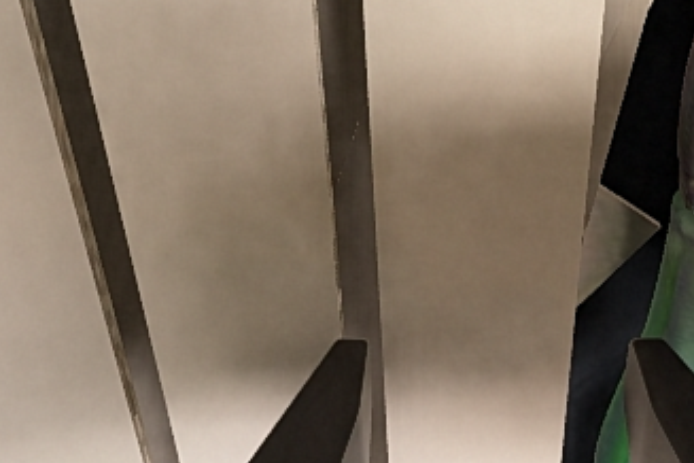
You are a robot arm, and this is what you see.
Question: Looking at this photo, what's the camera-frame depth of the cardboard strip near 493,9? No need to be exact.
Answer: 4 inches

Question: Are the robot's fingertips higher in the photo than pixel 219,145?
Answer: no

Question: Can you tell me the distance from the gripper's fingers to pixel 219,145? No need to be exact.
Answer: 2 inches

